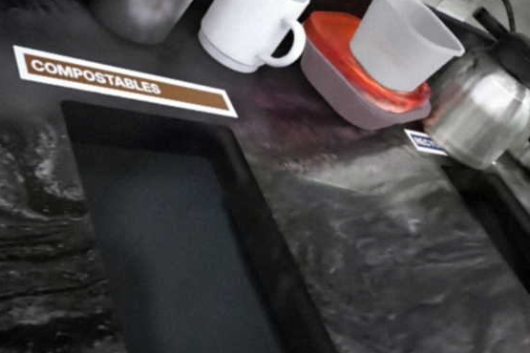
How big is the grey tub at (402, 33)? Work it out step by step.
Actual span ≈ 10.2 cm
Edge pixels: (368, 8), (430, 75)
Apparent span = √((430 - 368)² + (75 - 8)²) = 91 px
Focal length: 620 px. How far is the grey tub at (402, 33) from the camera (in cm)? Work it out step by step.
Distance = focal length · actual span / apparent span = 620 · 10.2 / 91 = 69.5 cm
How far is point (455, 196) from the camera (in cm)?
72.1
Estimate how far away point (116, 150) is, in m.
0.676
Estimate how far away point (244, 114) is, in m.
0.568
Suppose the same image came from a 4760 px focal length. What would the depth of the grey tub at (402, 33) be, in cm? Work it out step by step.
Distance = focal length · actual span / apparent span = 4760 · 10.2 / 91 = 533.5 cm
